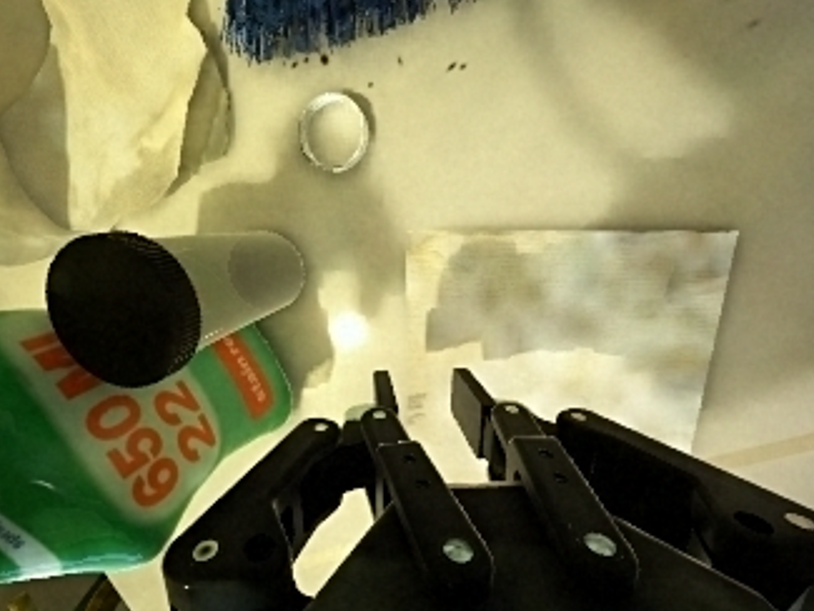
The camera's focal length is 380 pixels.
[request] Along the gripper's pointing direction, would the white bottle cap near 331,141 lie beyond a 0.1 meters advance?
[reply] No
[request] Determine whether the small bottle near 271,281 is positioned to the right of the gripper in the frame.
[reply] No
[request] what's the in-plane offset to the white bottle cap near 331,141 from the tool tip's line
[reply] 0.037 meters left / 0.109 meters up
[request] The crumpled paper towel near 116,113 — how much sideways and how much up or down to line up?
[reply] 0.159 meters left / 0.128 meters up
